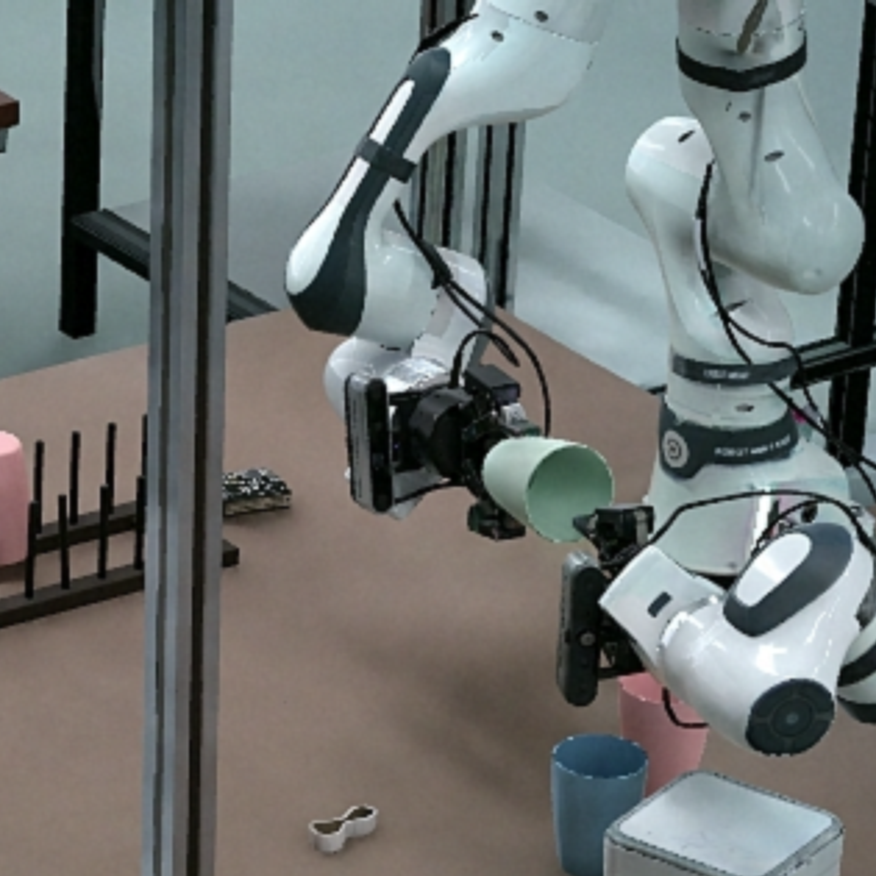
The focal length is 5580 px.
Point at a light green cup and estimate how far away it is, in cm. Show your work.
Position in the image: (565, 488)
Endpoints: (515, 519), (577, 445)
Size in pixels = √((577 - 515)² + (519 - 445)²) = 97 px
Actual size ≈ 8.2 cm
Distance = focal length × actual size / size in pixels = 5580 × 8.2 / 97 = 471.7 cm
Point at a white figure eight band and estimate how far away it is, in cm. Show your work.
Position in the image: (351, 827)
Endpoints: (308, 842), (375, 818)
Size in pixels = √((375 - 308)² + (842 - 818)²) = 71 px
Actual size ≈ 6.1 cm
Distance = focal length × actual size / size in pixels = 5580 × 6.1 / 71 = 479.4 cm
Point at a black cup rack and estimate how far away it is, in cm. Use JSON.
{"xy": [98, 521], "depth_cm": 512.0}
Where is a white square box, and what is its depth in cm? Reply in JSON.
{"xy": [724, 860], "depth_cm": 436.5}
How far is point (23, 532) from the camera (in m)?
5.03
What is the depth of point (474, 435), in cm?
460.3
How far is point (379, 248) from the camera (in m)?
4.72
